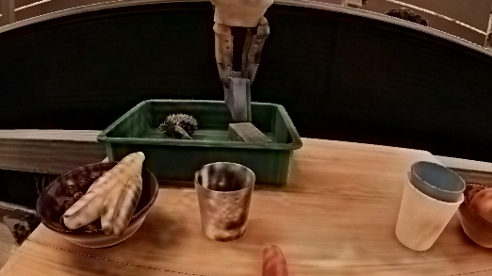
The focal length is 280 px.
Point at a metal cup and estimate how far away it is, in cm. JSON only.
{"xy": [215, 195], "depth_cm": 29.8}
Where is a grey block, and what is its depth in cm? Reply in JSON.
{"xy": [237, 92], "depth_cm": 40.6}
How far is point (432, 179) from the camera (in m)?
0.339
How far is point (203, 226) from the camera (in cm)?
34.4
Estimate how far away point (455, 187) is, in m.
0.304
